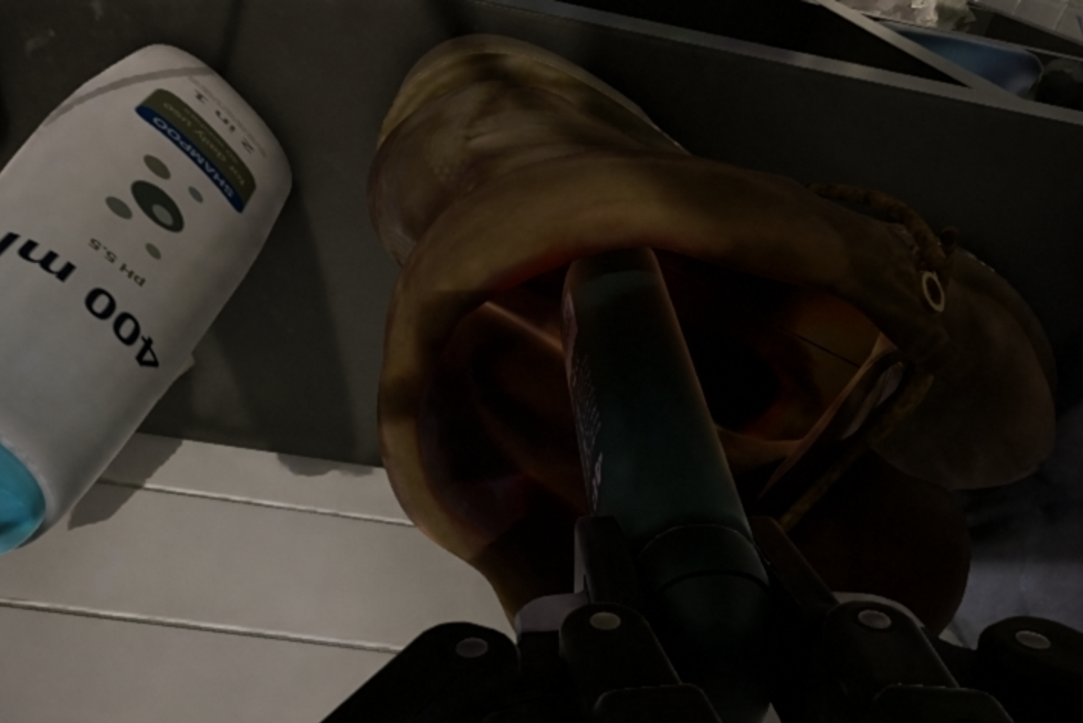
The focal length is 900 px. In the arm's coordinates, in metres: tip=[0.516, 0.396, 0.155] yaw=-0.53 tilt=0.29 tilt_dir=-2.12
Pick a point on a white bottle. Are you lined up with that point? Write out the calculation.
White bottle: at (164, 147)
Where the gripper would land: (607, 316)
Gap right in the picture ~ -0.127 m
Gap up in the picture ~ 0.037 m
Picture right, in the arm's axes = (cos(yaw), sin(yaw)) = (cos(-0.53), sin(-0.53)) = (0.863, -0.506)
Picture up, in the arm's axes = (-sin(yaw), cos(yaw)) = (0.506, 0.863)
Move = gap right * picture right + gap up * picture up = -0.127 * (0.863, -0.506) + 0.037 * (0.506, 0.863) = (-0.091, 0.096) m
Goal = tip + move = (0.516, 0.396) + (-0.091, 0.096) = (0.425, 0.492) m
Length of the move = sqrt((-0.091)**2 + 0.096**2) = 0.132 m
Lined up (within 0.02 m)? 0.132 >= 0.02, so no
